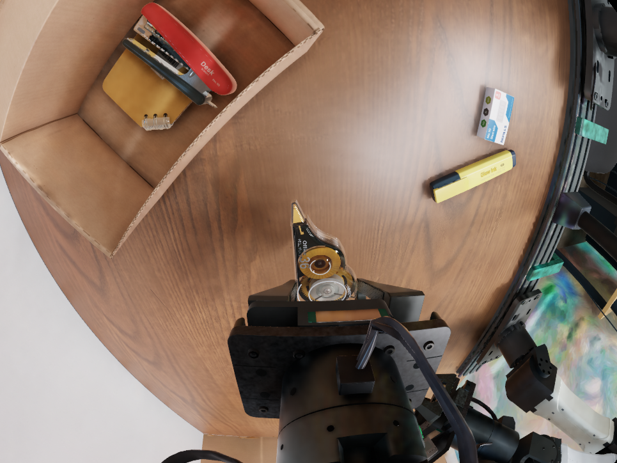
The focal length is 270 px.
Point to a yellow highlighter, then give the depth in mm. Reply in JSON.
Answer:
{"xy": [477, 169], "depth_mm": 227}

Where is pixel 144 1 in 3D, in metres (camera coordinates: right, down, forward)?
(-0.128, -0.183, 0.124)

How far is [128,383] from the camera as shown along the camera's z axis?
410mm

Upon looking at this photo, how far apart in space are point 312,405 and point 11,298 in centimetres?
41.7

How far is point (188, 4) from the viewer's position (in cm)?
14.1

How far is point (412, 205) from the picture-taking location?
0.854ft

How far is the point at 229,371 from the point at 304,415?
0.410 metres

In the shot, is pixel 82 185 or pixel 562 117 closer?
pixel 82 185

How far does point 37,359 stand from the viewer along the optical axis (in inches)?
8.06

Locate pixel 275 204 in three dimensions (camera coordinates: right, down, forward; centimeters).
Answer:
(-3.1, -2.5, 24.9)

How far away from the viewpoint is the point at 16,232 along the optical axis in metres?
0.208

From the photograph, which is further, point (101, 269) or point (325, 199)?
point (101, 269)

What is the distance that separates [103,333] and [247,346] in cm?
43.9

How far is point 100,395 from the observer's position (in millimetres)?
315

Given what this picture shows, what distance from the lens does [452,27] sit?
0.163 meters

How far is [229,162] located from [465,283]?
34.9 cm

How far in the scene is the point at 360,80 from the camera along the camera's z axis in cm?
19.2

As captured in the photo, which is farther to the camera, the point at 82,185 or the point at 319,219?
the point at 319,219
